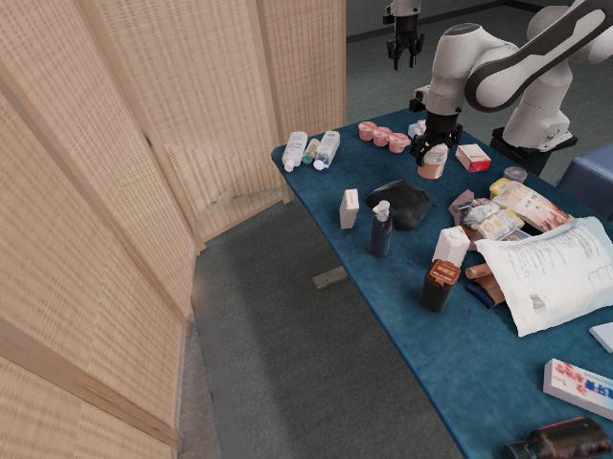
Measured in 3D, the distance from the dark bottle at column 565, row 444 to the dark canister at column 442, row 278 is 31.8 cm.
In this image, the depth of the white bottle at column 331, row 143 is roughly 117.7 cm.
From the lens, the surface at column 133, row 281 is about 114.0 cm away.
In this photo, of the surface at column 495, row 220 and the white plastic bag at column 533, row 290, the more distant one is the surface at column 495, row 220.
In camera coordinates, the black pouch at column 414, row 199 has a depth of 94.4 cm.
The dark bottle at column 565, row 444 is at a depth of 52.6 cm.
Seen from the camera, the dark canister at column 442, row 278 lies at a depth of 67.7 cm.
